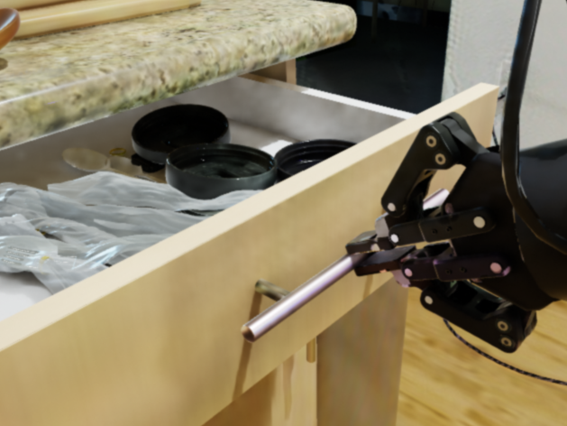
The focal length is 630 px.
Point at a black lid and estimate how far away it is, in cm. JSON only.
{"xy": [200, 178], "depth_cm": 49.8}
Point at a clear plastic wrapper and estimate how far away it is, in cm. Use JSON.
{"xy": [16, 256], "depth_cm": 42.1}
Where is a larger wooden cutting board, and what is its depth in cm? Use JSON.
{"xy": [150, 2], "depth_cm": 58.1}
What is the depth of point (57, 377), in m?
0.272
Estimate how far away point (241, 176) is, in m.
0.552
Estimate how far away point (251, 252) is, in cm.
34.8
